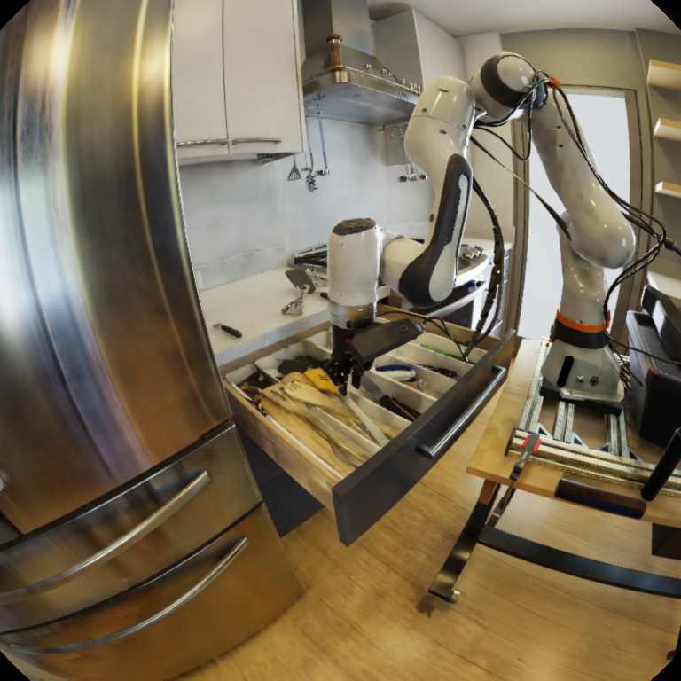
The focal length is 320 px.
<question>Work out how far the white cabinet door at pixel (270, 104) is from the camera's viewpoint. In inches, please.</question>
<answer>34.7</answer>
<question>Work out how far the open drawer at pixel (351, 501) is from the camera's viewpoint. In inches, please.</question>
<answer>16.1</answer>
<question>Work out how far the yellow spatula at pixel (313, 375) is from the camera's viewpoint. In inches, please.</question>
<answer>29.8</answer>
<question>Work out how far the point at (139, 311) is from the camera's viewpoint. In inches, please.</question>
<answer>14.1</answer>
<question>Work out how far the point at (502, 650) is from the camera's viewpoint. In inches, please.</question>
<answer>22.9</answer>
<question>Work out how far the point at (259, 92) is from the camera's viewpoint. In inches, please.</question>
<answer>32.9</answer>
